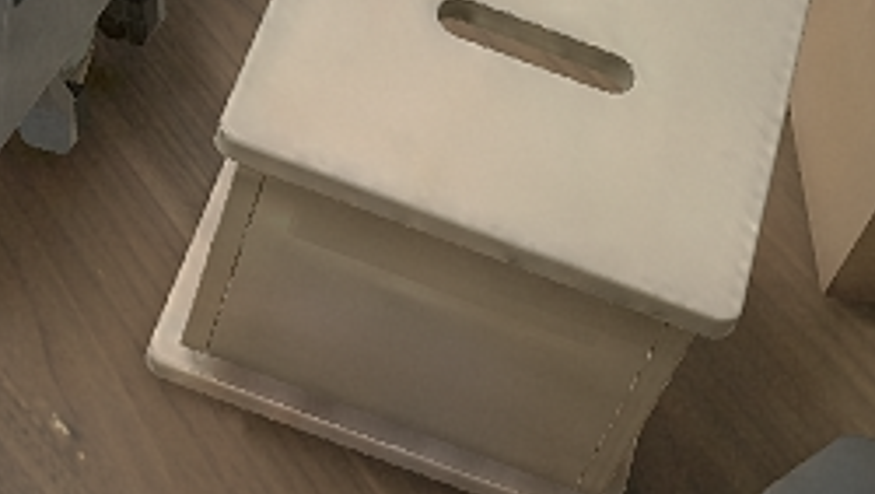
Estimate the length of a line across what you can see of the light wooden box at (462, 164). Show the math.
Actual size ≈ 14.9 cm
Opposite edges: (237, 80), (751, 272)
Apparent size = sqrt((751 - 237)^2 + (272 - 80)^2) = 549 px
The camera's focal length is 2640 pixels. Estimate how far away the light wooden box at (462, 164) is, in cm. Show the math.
Distance from the camera = focal length * actual size / apparent size = 2640 * 14.9 / 549 = 71.7 cm
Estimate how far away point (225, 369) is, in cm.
78.6
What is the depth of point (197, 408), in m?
0.788
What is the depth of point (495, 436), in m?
0.780
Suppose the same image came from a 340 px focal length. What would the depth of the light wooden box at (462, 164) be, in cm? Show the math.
Distance from the camera = focal length * actual size / apparent size = 340 * 14.9 / 549 = 9.2 cm
